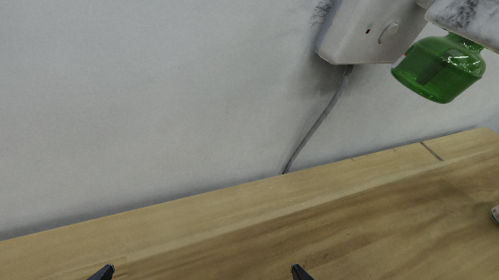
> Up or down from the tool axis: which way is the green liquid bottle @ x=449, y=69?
up
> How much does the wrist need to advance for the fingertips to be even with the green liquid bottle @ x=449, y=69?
6.9 centimetres
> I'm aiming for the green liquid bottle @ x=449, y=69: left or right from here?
right
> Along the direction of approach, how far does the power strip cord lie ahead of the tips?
20.8 centimetres
